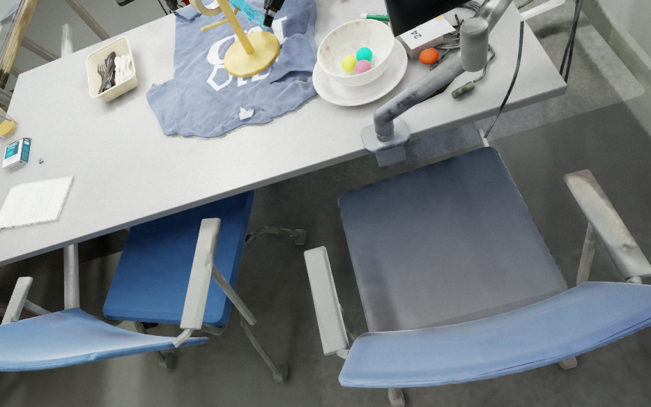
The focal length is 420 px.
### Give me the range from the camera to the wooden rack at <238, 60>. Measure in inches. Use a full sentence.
In this image, the depth of the wooden rack at <238, 60> is roughly 44.8 in.

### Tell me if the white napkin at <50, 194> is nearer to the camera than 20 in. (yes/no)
no

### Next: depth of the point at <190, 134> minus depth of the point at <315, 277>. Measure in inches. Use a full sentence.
The depth gap between the point at <315, 277> and the farther point at <190, 134> is 7.0 in.

